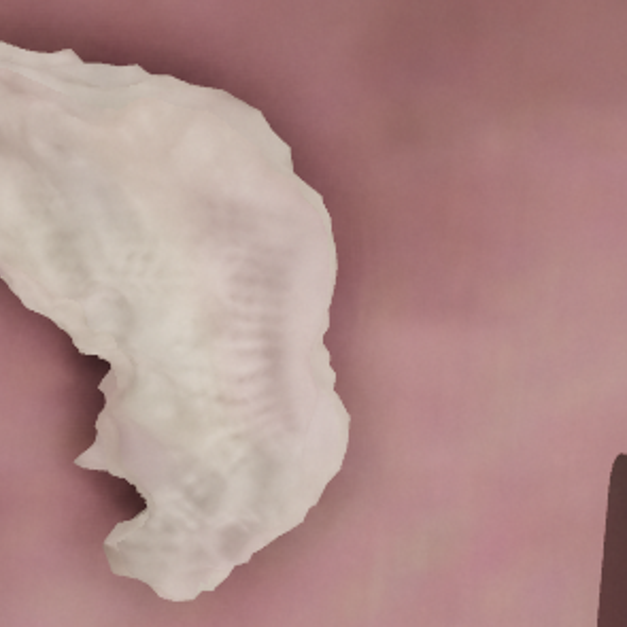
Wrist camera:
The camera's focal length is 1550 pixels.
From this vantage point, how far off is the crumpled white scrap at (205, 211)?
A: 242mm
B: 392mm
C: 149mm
C
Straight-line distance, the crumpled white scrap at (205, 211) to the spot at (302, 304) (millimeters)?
13mm
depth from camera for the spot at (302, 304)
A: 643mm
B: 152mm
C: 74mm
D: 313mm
B
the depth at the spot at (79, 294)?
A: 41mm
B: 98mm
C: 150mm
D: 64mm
C
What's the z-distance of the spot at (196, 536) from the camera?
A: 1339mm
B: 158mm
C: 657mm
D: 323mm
B
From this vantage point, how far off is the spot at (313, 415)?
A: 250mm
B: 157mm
B
